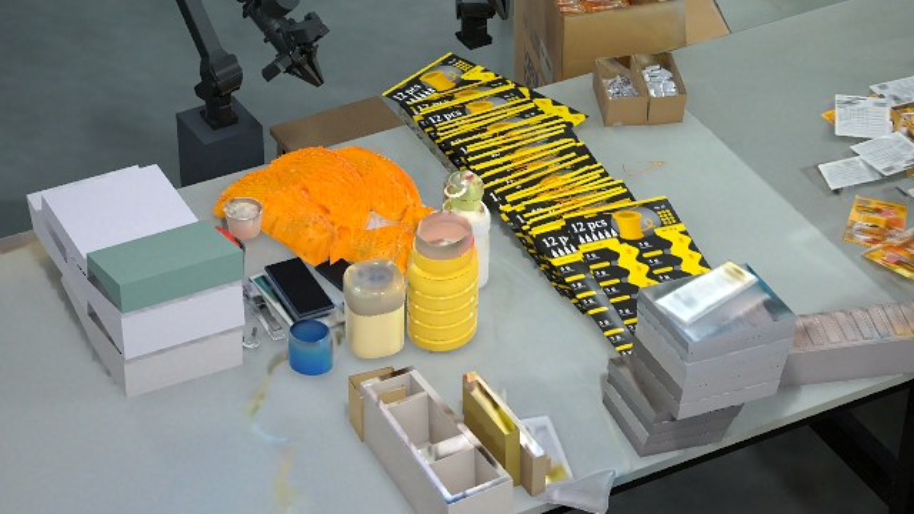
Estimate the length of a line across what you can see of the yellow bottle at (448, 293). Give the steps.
Real size: about 13.5 cm
Edges: (407, 293), (478, 293)
Size in the image = 478 - 407 = 71 px
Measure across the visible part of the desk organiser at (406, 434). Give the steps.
Real size: about 16.5 cm
Edges: (395, 484), (464, 424)
Size in the image = sqrt((464 - 395)^2 + (484 - 424)^2) = 91 px
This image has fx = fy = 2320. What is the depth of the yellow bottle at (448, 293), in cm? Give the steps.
Distance = focal length * real size / size in the image = 2320 * 13.5 / 71 = 441.1 cm
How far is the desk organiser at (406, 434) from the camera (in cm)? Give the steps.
Distance = focal length * real size / size in the image = 2320 * 16.5 / 91 = 420.7 cm
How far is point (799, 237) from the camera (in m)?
4.712
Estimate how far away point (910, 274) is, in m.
4.588
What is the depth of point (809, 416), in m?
4.300
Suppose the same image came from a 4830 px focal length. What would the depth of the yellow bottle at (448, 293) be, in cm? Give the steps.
Distance = focal length * real size / size in the image = 4830 * 13.5 / 71 = 918.4 cm
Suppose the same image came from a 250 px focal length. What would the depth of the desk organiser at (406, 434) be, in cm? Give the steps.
Distance = focal length * real size / size in the image = 250 * 16.5 / 91 = 45.3 cm
